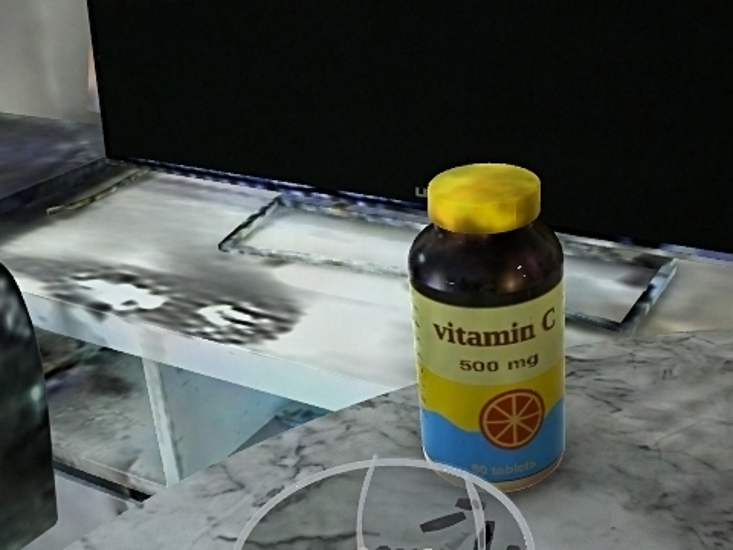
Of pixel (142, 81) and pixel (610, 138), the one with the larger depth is pixel (142, 81).
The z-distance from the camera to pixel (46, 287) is 108 centimeters.
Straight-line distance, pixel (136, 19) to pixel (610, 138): 58 centimeters.
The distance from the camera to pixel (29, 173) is 134 centimeters.
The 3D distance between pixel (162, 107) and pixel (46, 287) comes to 27 centimeters.
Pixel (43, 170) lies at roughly 134 centimeters from the camera.
